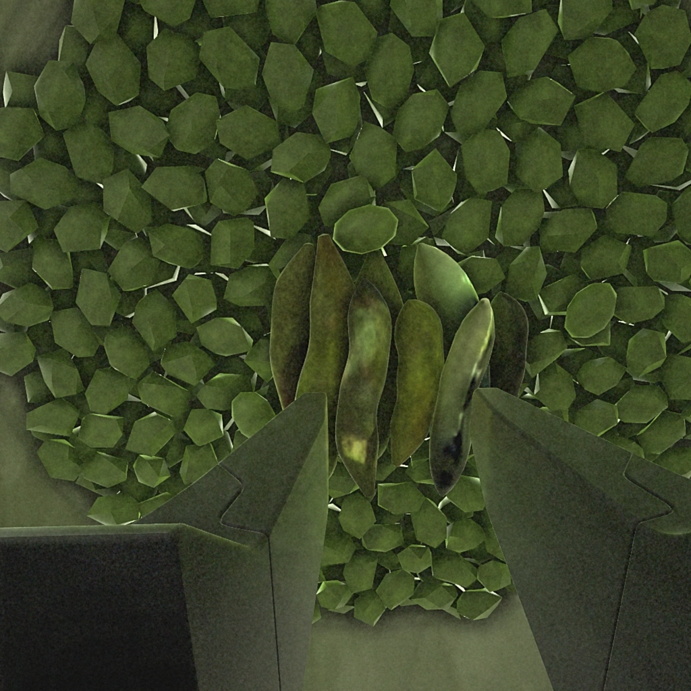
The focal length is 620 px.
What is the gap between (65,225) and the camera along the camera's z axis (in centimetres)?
13.0

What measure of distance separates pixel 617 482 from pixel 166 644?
0.05 m

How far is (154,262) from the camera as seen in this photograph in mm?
135

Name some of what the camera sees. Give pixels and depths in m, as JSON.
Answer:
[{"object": "green oval disc", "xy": [373, 223], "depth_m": 0.123}, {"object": "green pod", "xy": [362, 449], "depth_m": 0.126}]

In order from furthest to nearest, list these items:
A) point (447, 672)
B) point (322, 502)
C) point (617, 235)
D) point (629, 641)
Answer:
point (447, 672), point (617, 235), point (322, 502), point (629, 641)

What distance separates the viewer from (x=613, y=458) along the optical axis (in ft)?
0.25

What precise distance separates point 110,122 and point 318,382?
0.07 meters

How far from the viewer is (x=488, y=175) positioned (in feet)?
0.41

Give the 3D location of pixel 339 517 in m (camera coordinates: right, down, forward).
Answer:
(-0.002, 0.045, 0.163)

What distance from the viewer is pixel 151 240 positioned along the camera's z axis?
0.433ft

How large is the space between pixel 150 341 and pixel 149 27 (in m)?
0.07

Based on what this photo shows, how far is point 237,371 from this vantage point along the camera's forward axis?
14.9cm

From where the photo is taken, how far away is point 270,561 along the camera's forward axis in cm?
6.1

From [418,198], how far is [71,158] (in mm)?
72

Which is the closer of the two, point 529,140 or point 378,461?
point 529,140

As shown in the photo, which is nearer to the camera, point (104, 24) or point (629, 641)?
point (629, 641)

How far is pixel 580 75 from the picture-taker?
0.12 meters

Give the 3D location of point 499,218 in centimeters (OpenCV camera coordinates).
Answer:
(3.3, -2.8, 13.4)
